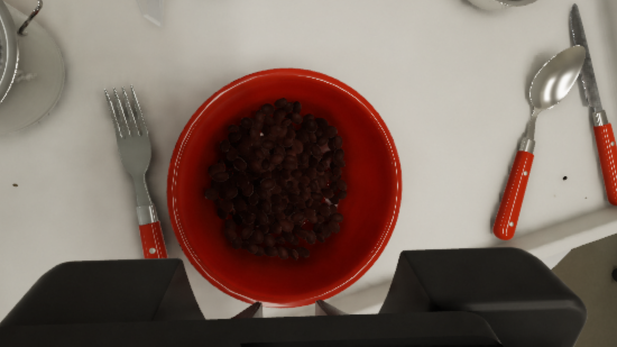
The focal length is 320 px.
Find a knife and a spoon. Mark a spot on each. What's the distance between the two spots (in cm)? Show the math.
Knife: pixel (615, 191), depth ~ 32.9 cm
Spoon: pixel (559, 84), depth ~ 31.8 cm
Gap across the image ~ 12.5 cm
Depth gap = 32.9 - 31.8 = 1.1 cm
Straight-line distance = sqrt(gap across the image**2 + depth gap**2) = sqrt(12.5**2 + 1.1**2) = 12.5 cm
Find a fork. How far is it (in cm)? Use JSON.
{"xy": [148, 222], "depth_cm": 24.6}
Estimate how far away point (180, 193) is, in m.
0.208
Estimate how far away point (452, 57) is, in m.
0.304
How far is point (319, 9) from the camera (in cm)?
27.9
